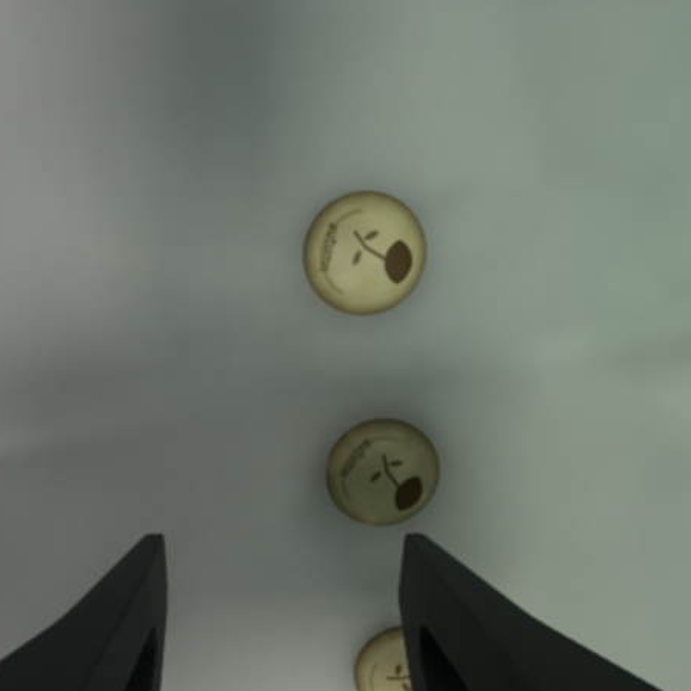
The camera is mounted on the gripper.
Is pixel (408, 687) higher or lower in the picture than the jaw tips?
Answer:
lower
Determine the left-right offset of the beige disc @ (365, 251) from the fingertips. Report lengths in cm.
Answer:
right by 1.7
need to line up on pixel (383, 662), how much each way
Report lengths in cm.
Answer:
right by 2.5, down by 5.1
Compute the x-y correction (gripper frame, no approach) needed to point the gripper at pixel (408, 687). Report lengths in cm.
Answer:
right by 3.1, down by 5.8
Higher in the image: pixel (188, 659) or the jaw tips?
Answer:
the jaw tips
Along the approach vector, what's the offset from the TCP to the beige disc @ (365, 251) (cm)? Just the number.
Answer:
4.5
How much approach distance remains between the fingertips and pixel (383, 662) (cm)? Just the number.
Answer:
2.6
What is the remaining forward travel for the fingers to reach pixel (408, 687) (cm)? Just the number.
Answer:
2.4
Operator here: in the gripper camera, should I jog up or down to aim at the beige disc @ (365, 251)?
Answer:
up
